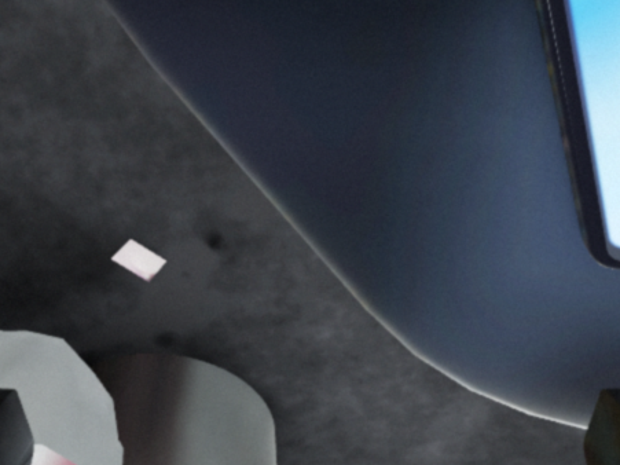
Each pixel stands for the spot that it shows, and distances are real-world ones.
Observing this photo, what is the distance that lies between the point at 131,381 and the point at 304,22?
0.657 meters

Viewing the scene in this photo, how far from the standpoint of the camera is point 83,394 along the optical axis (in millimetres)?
567

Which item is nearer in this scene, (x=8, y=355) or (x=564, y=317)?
(x=564, y=317)

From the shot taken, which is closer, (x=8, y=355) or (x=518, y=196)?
(x=518, y=196)

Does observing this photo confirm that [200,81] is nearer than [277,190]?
Yes

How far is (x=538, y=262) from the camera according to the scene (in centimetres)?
21.9

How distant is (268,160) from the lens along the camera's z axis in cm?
20.0

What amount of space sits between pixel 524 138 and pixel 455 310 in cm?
6.5

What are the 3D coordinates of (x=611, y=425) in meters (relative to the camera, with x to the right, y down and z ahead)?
(0.045, 0.029, 0.103)

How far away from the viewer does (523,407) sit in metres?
0.270

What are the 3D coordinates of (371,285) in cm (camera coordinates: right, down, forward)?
(2.0, 1.7, 22.8)

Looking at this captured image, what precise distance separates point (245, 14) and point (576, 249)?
0.407 feet

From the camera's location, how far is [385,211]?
0.207 meters

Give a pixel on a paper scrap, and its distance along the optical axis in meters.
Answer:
[138, 264], 0.716 meters

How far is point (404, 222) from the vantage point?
209mm

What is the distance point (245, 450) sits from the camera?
0.749m

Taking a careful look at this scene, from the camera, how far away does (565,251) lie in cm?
21.7

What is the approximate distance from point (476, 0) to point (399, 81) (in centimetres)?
2.7
